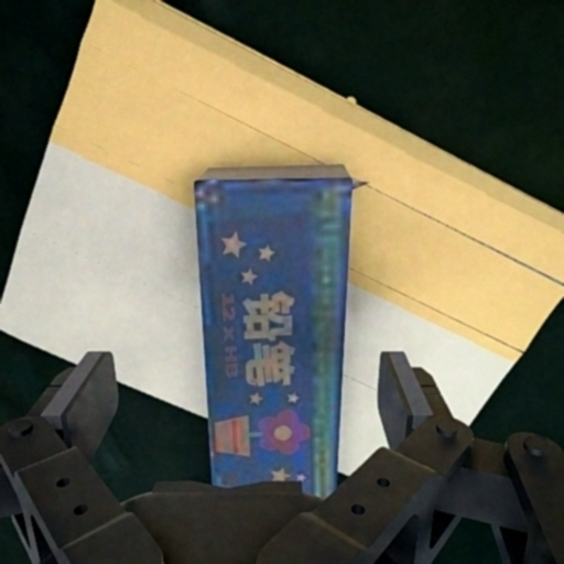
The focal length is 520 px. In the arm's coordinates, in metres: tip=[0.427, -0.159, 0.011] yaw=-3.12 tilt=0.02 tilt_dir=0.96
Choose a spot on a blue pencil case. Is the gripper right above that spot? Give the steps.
Blue pencil case: at (293, 332)
Spot straight below the gripper: (252, 335)
Gap right in the image ≈ 0.016 m
Gap up in the image ≈ 0.002 m
Image right, in the arm's axes = (cos(yaw), sin(yaw)) = (cos(-3.12), sin(-3.12)) = (-1.000, -0.022)
Image up, in the arm's axes = (-sin(yaw), cos(yaw)) = (0.022, -1.000)
Move = gap right × image right + gap up × image up = 0.016 × (-1.000, -0.022) + 0.002 × (0.022, -1.000) = (-0.016, -0.002) m
Target = tip + move = (0.427, -0.159) + (-0.016, -0.002) = (0.411, -0.161) m
Distance to move = √((-0.016)² + (-0.002)²) = 0.016 m
Lined up (within 0.02 m)? 0.016 < 0.02, so yes
